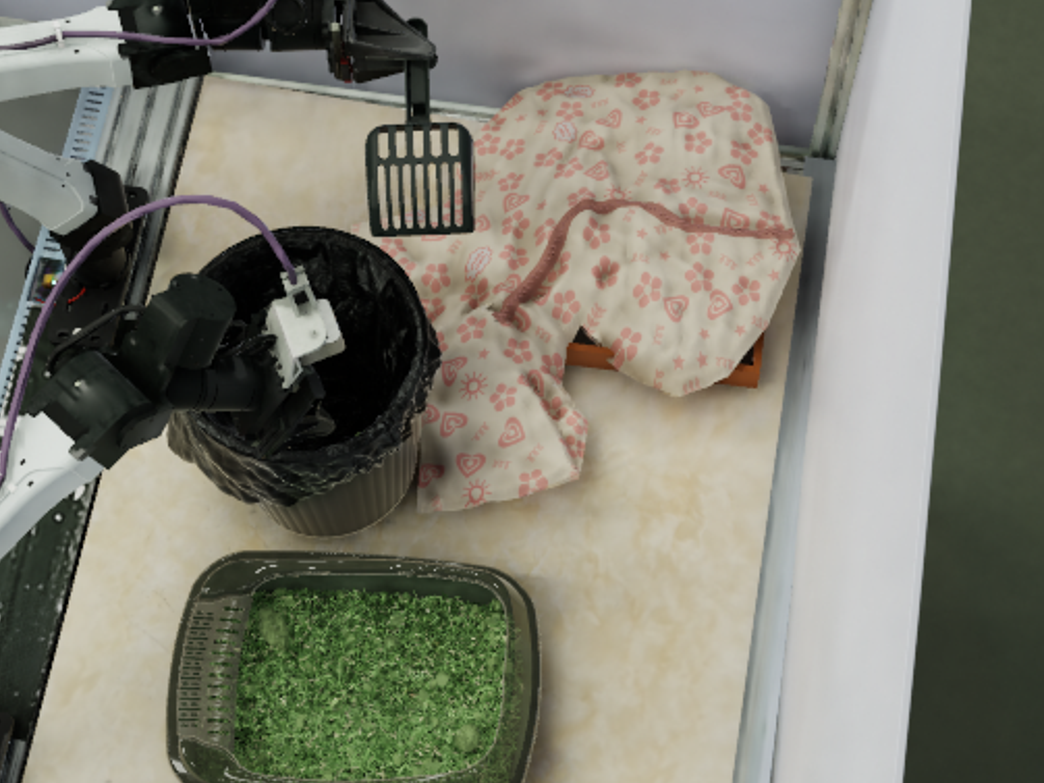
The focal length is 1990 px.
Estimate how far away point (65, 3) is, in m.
2.28
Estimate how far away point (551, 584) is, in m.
2.07
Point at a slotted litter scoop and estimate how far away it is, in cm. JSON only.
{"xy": [422, 96], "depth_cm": 184.2}
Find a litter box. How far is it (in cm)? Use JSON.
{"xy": [245, 574], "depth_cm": 198.4}
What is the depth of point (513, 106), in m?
2.28
